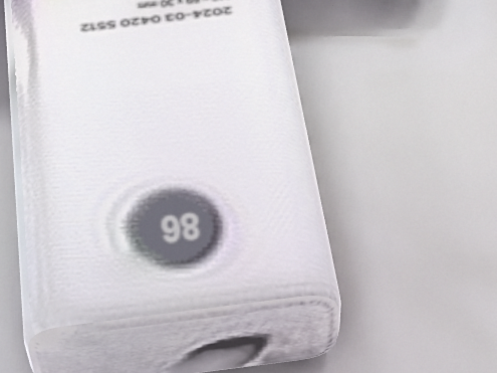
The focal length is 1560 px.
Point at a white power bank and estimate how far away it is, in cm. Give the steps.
Position in the image: (110, 45)
Edges: (13, 151), (303, 115)
Apparent size = sqrt((303 - 13)^2 + (151 - 115)^2) = 292 px
True size ≈ 6.8 cm
Depth = focal length * true size / apparent size = 1560 * 6.8 / 292 = 36.3 cm
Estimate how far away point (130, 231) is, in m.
0.345
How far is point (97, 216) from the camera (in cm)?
34.8
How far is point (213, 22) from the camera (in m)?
0.380
